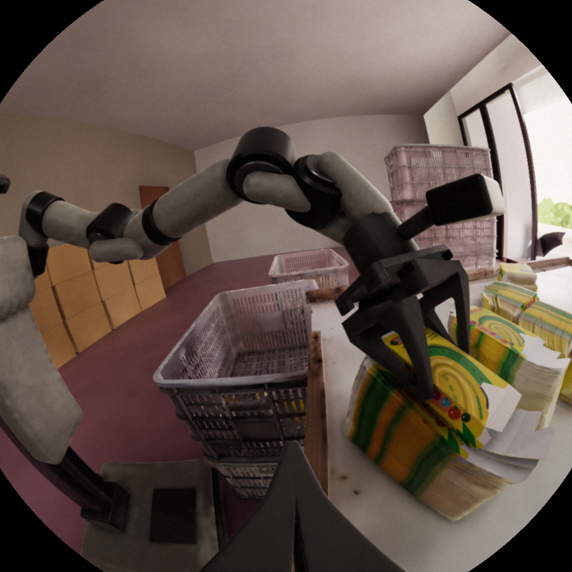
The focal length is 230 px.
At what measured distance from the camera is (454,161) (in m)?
0.877

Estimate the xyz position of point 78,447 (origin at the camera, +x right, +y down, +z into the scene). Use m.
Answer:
(-1.166, 0.909, 0.706)

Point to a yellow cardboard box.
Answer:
(470, 445)

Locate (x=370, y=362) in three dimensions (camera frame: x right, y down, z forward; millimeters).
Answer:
(75, 69, 192)

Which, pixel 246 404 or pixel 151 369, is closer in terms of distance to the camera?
pixel 246 404

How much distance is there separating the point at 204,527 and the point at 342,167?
821 mm

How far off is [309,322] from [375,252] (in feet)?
2.831

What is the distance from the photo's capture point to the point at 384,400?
0.170m

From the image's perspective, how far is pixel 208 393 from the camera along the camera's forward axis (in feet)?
1.363

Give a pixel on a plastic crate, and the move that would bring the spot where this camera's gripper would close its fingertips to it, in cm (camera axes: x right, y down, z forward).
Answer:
(253,425), offset (-7.4, 25.1, 38.2)

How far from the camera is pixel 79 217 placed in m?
0.280

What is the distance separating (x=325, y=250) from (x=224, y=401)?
4.640ft

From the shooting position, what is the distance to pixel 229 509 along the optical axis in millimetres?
549

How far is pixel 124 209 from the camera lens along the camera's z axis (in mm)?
294

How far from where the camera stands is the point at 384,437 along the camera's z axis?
0.171 meters

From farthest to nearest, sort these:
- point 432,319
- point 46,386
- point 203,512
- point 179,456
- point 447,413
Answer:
point 179,456
point 203,512
point 46,386
point 432,319
point 447,413

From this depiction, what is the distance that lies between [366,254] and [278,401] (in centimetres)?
37.2

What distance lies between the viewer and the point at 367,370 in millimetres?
191

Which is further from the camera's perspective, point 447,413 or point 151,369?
point 151,369
